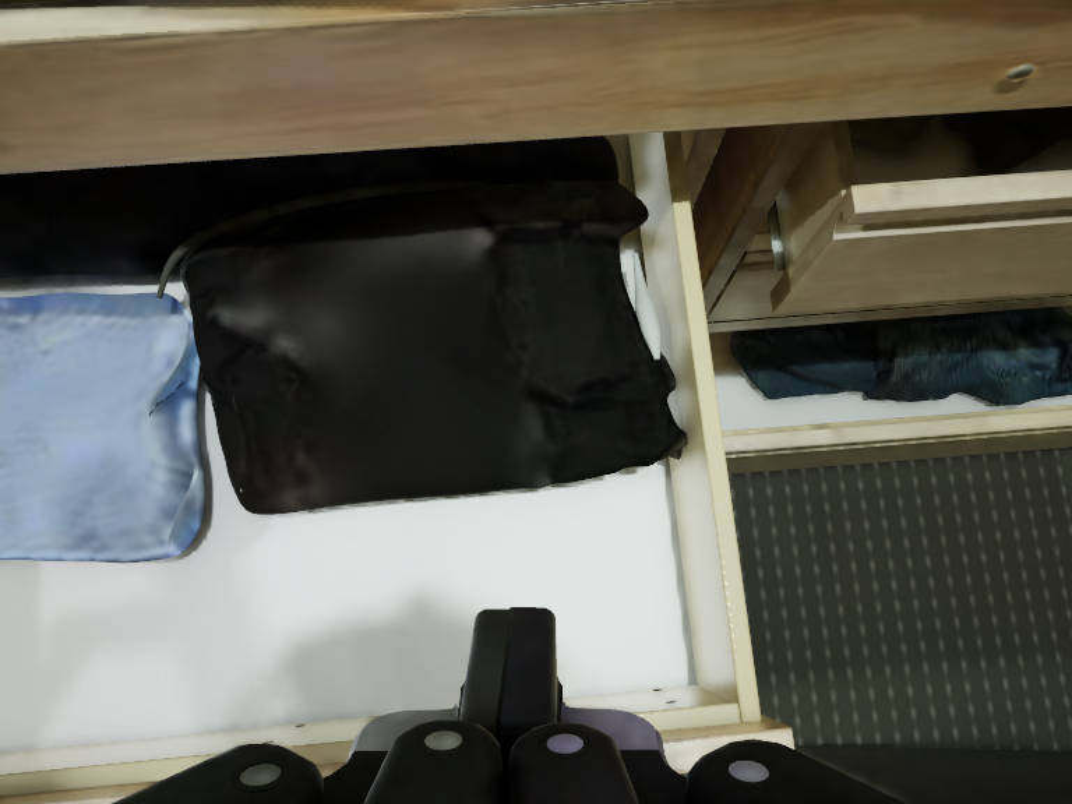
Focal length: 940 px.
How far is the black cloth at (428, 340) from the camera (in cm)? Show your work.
Actual size ≈ 32.3 cm
Edge pixels: (201, 373), (655, 308)
Size in the image = √((655 - 201)² + (373 - 308)²) = 459 px
Distance = focal length × actual size / size in the image = 940 × 32.3 / 459 = 66.1 cm
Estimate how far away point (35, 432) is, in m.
0.673
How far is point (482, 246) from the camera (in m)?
0.660
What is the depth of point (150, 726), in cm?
68.4
